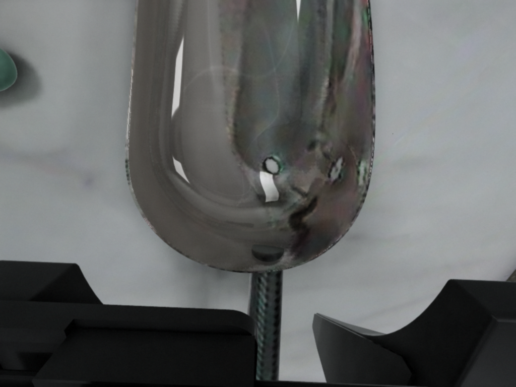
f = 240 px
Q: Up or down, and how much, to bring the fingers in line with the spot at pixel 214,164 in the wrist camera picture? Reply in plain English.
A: The up/down offset of the spot at pixel 214,164 from the tool axis, in the gripper frame, is 0.094 m up.
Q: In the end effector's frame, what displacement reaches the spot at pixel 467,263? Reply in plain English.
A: In the tool frame, the spot at pixel 467,263 is offset from the fingertips by 0.171 m right, 0.003 m up and 0.050 m forward.
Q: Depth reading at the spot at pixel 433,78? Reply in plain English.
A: From where the picture was taken, the spot at pixel 433,78 is about 0.130 m away.
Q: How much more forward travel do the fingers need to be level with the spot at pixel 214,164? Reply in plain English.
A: The forward distance from the fingertips along the gripper's axis to the spot at pixel 214,164 is 0.017 m.
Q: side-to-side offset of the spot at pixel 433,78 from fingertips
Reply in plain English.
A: Laterally, the spot at pixel 433,78 lies away from the gripper tips by 0.098 m right.
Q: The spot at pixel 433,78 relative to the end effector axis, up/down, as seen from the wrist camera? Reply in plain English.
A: In the gripper's frame, the spot at pixel 433,78 sits relative to its pointing line, up or down, at 0.138 m up.
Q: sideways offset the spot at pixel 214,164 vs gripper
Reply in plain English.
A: In the left-right direction, the spot at pixel 214,164 is displaced from the claw by 0.023 m left.
